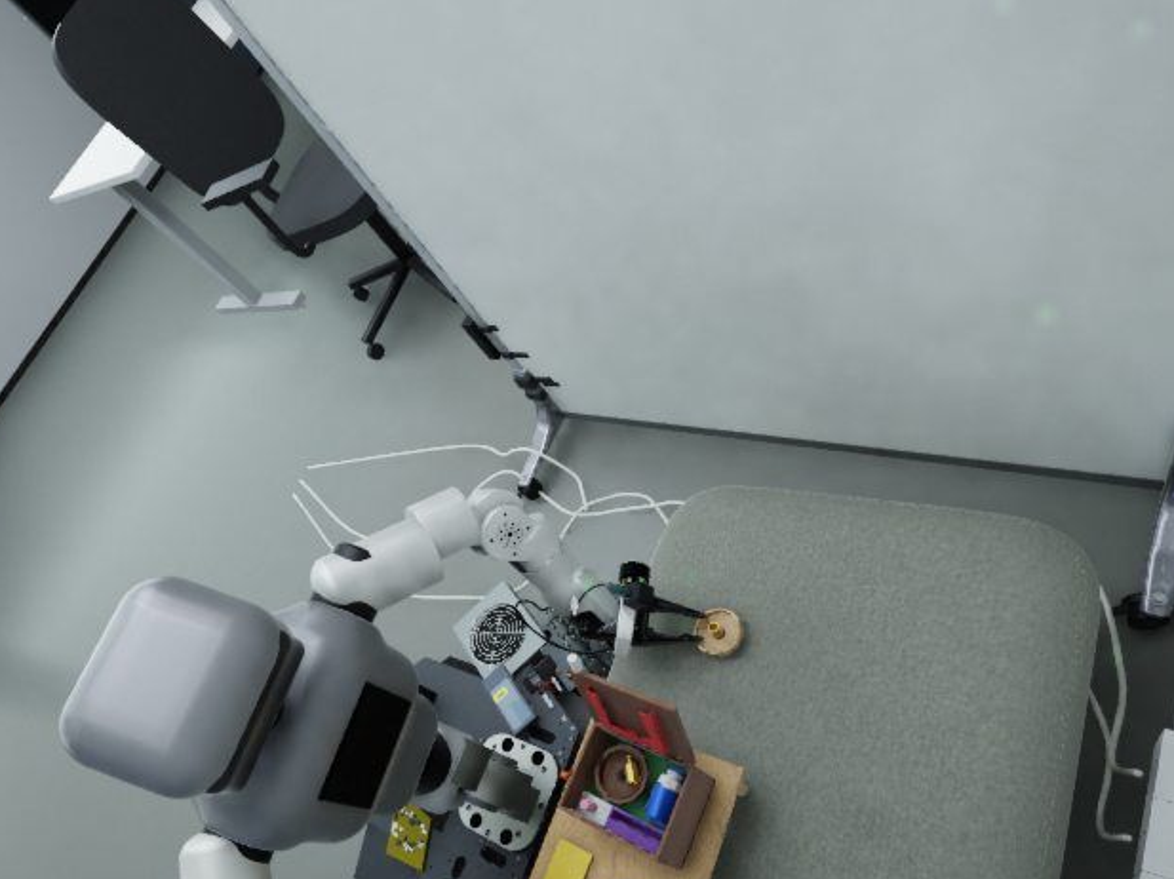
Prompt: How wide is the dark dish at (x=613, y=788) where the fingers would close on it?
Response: 6.5 cm

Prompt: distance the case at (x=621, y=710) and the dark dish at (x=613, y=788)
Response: 12.7 cm

